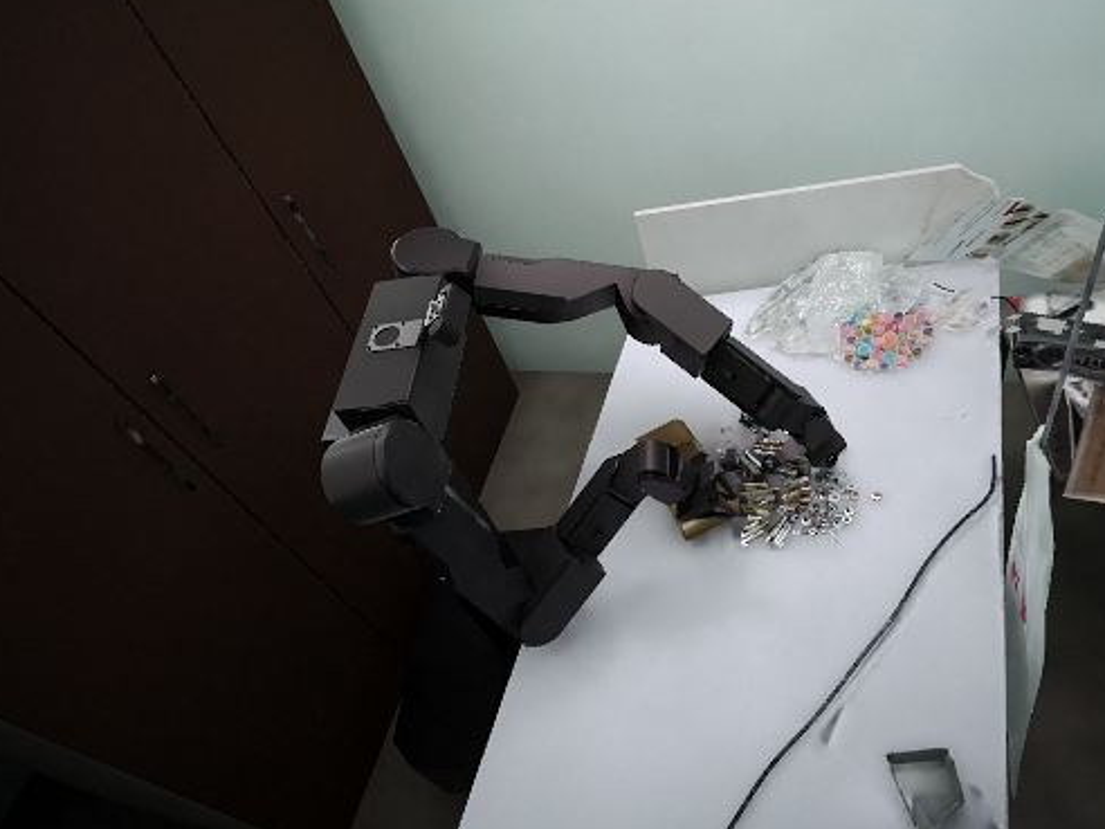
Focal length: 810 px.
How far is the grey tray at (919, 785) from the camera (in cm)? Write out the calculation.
Real size ~ 7.8 cm
Edge pixels: (903, 797), (956, 775)
Size in pixels = sqrt((956 - 903)**2 + (797 - 775)**2) = 57 px
Depth = focal length * real size / size in pixels = 810 * 7.8 / 57 = 110.8 cm
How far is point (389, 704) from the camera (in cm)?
213.6
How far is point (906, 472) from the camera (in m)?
1.42
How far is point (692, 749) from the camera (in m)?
1.20
